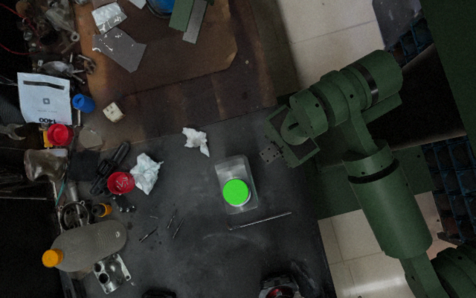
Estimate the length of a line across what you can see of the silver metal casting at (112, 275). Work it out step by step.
True span ≈ 7.0 cm
Endpoints: (103, 259), (118, 286)
Apparent span = √((118 - 103)² + (286 - 259)²) = 31 px
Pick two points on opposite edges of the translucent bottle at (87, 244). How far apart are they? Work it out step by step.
True span ≈ 7.8 cm
Endpoints: (79, 226), (96, 261)
Apparent span = √((96 - 79)² + (261 - 226)²) = 39 px
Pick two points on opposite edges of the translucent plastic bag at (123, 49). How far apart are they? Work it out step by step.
True span ≈ 11.9 cm
Endpoints: (97, 34), (140, 60)
Apparent span = √((140 - 97)² + (60 - 34)²) = 50 px
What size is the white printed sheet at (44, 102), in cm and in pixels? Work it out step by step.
True span ≈ 11.7 cm
Endpoints: (44, 75), (44, 122)
Apparent span = 122 - 75 = 47 px
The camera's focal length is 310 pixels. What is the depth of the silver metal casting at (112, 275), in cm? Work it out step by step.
Distance = focal length × true span / apparent span = 310 × 7.0 / 31 = 70.0 cm
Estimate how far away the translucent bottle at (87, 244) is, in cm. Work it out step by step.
Distance = focal length × true span / apparent span = 310 × 7.8 / 39 = 62.0 cm
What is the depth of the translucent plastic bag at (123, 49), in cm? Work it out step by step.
Distance = focal length × true span / apparent span = 310 × 11.9 / 50 = 73.8 cm
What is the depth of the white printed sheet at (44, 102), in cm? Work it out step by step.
Distance = focal length × true span / apparent span = 310 × 11.7 / 47 = 77.2 cm
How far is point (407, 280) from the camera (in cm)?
43.4
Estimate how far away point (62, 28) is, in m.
0.797
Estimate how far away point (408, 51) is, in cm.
140.1
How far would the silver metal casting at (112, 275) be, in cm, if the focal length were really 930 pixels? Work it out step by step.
Distance = focal length × true span / apparent span = 930 × 7.0 / 31 = 210.0 cm
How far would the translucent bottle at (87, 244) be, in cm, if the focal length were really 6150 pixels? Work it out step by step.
Distance = focal length × true span / apparent span = 6150 × 7.8 / 39 = 1230.0 cm
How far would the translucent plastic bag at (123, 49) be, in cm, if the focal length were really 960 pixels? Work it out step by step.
Distance = focal length × true span / apparent span = 960 × 11.9 / 50 = 228.5 cm
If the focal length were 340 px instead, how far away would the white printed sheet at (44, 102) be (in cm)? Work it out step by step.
Distance = focal length × true span / apparent span = 340 × 11.7 / 47 = 84.6 cm
